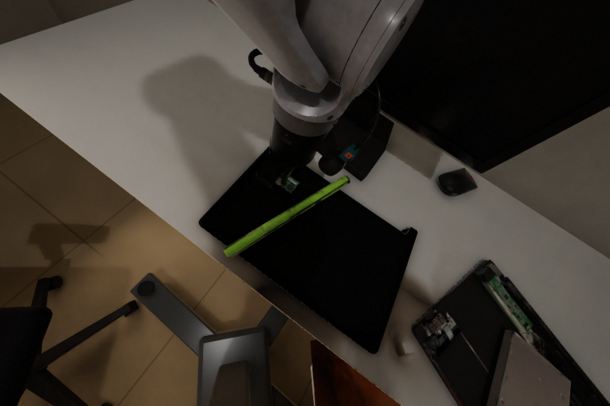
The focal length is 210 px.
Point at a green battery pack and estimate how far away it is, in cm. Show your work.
Pixel: (278, 219)
Endpoints: (225, 254), (348, 177)
Apparent span = √((348 - 225)² + (254 - 177)²) = 145 px
True span ≈ 26.3 cm
Depth = focal length · true span / apparent span = 210 · 26.3 / 145 = 38.1 cm
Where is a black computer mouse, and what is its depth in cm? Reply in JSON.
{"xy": [449, 181], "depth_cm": 46.9}
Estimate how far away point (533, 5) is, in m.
0.211
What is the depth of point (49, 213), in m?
0.978
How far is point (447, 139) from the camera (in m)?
0.337
